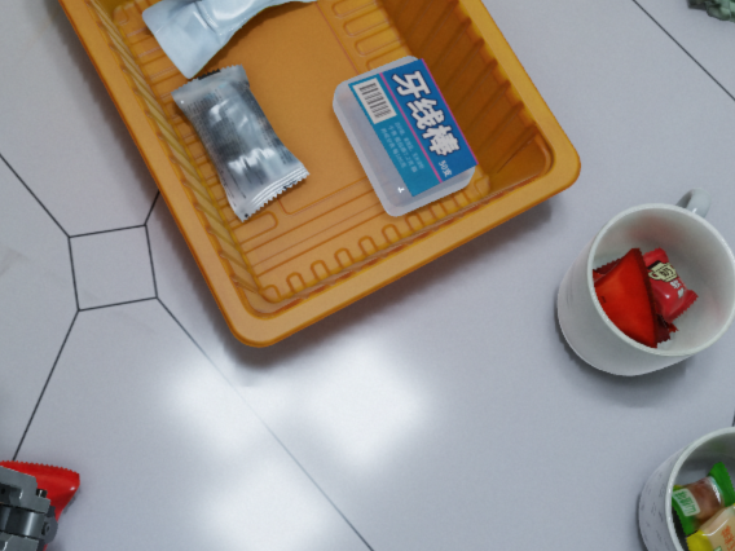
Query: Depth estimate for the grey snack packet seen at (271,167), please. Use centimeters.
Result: Around 62.2cm.
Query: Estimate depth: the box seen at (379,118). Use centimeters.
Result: Around 61.8cm.
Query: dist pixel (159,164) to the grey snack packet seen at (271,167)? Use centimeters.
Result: Around 7.6cm.
